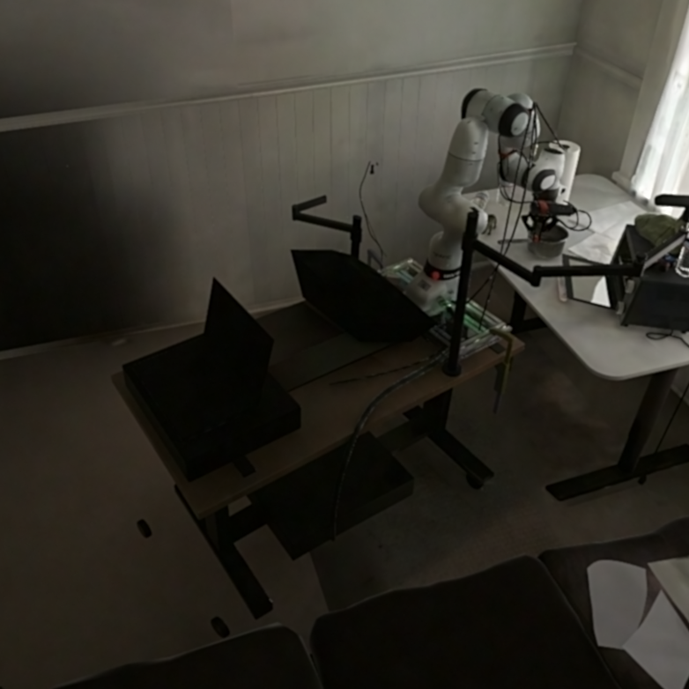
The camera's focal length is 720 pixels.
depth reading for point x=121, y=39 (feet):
9
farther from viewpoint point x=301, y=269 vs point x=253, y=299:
point x=253, y=299
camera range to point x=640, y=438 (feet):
9
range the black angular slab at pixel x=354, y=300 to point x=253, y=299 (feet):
5
